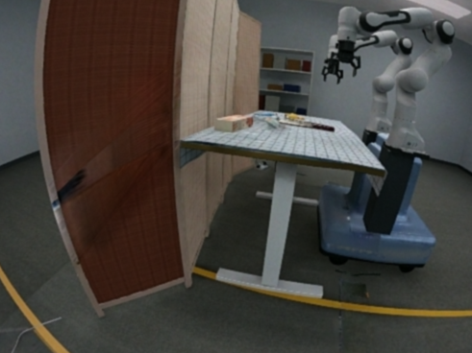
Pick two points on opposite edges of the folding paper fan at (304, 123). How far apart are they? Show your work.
Actual size ≈ 31.2 cm
Opposite edges: (281, 119), (334, 130)
Size in the image = sqrt((334 - 281)^2 + (130 - 119)^2) = 54 px
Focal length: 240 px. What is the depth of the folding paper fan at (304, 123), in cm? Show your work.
Distance from the camera = focal length * actual size / size in the image = 240 * 31.2 / 54 = 138.7 cm
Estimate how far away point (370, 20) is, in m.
0.736
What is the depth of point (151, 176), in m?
0.810
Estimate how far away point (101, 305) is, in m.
0.801
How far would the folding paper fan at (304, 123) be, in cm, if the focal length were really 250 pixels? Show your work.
Distance from the camera = focal length * actual size / size in the image = 250 * 31.2 / 54 = 144.4 cm
